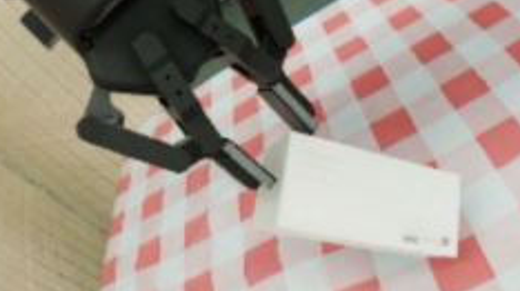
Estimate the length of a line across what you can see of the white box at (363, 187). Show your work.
Actual size ≈ 5.7 cm
Opposite edges: (352, 246), (370, 151)
Size in pixels = √((370 - 352)² + (246 - 151)²) = 97 px
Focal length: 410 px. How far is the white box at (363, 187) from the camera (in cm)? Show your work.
Distance from the camera = focal length · actual size / size in pixels = 410 · 5.7 / 97 = 24.1 cm
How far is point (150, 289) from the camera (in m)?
0.416
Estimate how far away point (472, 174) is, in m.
0.306
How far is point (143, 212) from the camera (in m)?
0.516
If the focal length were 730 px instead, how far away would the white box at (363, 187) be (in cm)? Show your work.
Distance from the camera = focal length · actual size / size in pixels = 730 · 5.7 / 97 = 42.9 cm
